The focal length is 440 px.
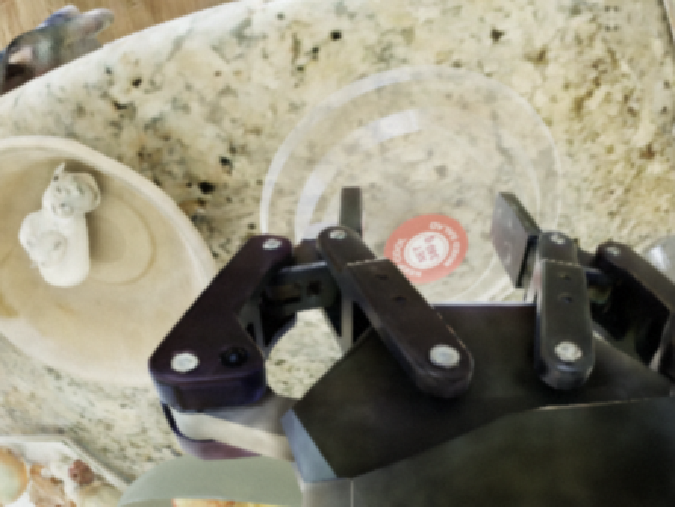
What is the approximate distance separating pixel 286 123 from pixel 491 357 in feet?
0.662

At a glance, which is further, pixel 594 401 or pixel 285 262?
pixel 285 262

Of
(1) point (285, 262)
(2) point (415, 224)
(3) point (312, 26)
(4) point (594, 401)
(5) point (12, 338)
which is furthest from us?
(5) point (12, 338)

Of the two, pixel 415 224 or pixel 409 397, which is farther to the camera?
pixel 415 224

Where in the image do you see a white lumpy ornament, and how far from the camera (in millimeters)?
(64,253), 245 millimeters

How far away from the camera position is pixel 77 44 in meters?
0.449

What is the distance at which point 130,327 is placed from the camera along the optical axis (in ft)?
1.047

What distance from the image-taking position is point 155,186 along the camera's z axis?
20.5 cm

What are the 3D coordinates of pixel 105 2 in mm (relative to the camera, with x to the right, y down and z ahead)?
(-633, -654, 913)

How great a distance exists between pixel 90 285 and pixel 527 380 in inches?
13.14

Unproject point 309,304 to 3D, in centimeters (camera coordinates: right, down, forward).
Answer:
(-0.8, 1.5, 12.6)

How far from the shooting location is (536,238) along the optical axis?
0.426 feet

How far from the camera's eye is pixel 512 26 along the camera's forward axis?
21.6cm

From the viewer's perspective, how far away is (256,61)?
22.5 cm

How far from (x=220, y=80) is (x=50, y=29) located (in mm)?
350

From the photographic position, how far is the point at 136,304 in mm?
322

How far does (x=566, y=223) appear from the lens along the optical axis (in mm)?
306

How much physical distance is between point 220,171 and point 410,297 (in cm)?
20.5
